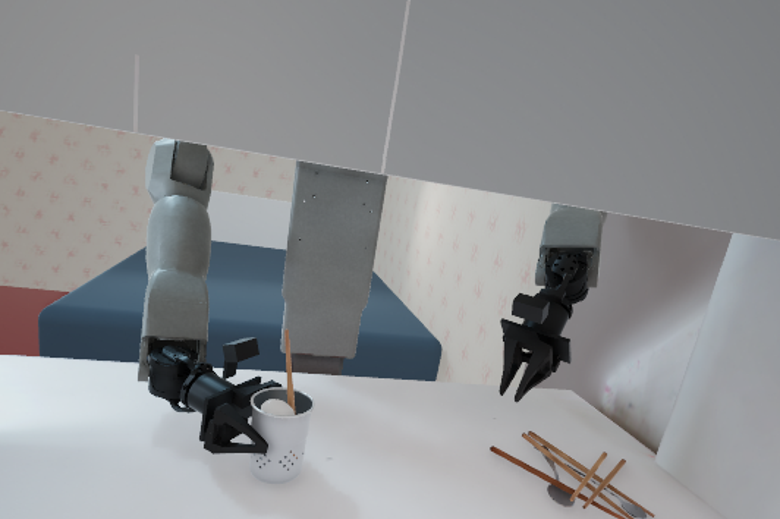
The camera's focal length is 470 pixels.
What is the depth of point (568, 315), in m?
0.706
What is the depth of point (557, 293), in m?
0.694
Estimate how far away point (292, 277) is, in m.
0.982
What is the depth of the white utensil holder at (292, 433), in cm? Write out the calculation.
Actual span: about 12.7 cm
Opposite edges: (280, 483), (283, 387)
Span in the image = sqrt((283 - 280)^2 + (483 - 387)^2) = 96 px
Distance = focal length * actual span / span in the image = 470 * 12.7 / 96 = 62.2 cm
